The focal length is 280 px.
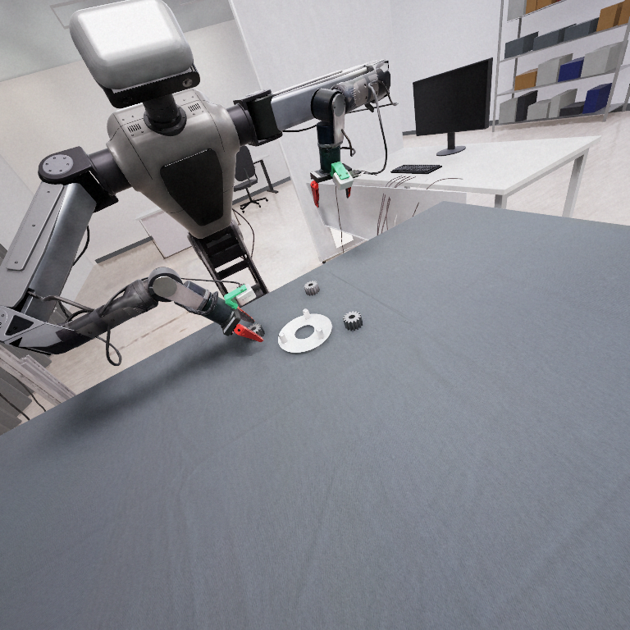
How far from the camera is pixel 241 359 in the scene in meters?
0.687

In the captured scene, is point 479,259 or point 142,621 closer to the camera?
point 142,621

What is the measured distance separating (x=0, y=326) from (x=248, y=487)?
520mm

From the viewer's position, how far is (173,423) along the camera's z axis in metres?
0.588

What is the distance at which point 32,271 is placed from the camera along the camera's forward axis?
1.775 ft

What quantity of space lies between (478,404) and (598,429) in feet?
0.441

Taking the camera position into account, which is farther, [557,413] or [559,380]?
[559,380]

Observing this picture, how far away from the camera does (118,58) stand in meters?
0.484

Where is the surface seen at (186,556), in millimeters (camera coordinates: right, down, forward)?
(-176, 332, 389)

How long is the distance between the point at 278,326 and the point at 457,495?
520 mm

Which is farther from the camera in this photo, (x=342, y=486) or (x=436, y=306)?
(x=436, y=306)

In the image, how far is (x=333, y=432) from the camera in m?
0.469

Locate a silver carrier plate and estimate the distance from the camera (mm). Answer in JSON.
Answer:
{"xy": [321, 337], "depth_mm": 646}

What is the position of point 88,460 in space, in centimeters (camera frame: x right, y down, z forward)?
(-46.2, 29.7, 57.6)

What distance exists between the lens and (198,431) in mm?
554

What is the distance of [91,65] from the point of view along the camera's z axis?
48.3 centimetres

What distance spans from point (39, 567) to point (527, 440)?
0.743m

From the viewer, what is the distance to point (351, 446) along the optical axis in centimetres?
44.2
